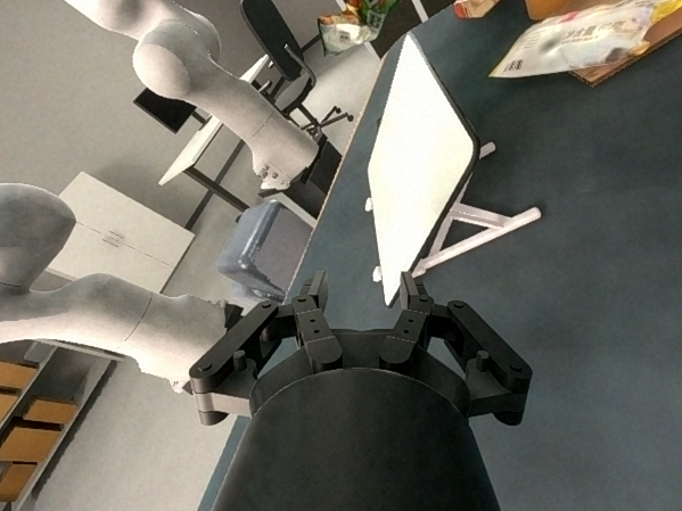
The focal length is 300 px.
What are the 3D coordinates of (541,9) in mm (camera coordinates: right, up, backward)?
(344, 421, -466)

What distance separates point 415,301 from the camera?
0.17 m

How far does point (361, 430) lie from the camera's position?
6.9 centimetres

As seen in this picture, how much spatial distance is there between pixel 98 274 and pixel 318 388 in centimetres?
59.0

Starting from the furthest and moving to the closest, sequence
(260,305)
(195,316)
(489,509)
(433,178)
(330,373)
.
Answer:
1. (195,316)
2. (433,178)
3. (260,305)
4. (330,373)
5. (489,509)

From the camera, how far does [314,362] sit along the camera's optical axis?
11.7 centimetres

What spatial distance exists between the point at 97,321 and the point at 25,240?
143 millimetres

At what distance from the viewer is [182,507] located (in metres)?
1.60

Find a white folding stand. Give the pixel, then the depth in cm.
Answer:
(496,224), 32.7 cm

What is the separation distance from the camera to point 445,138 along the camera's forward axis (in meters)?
0.25

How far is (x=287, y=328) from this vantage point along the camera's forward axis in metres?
0.17

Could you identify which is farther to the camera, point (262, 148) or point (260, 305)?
point (262, 148)

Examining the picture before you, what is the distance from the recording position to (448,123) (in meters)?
0.24

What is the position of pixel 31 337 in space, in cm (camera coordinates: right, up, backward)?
(-43.6, -11.4, -48.0)

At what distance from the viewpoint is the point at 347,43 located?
0.59 metres

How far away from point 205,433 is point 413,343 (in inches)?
80.36

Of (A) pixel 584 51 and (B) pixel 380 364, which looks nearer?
(B) pixel 380 364

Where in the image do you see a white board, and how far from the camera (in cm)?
(422, 178), 28.7 cm

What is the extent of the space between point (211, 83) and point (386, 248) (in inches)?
20.40
